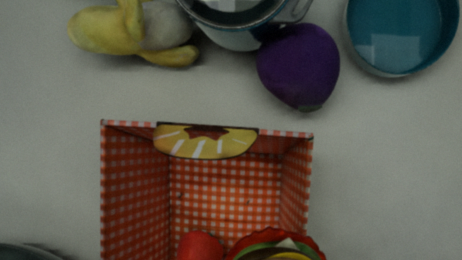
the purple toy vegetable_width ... 82 mm.
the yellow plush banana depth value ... 282 mm.
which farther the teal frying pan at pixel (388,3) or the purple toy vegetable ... The teal frying pan.
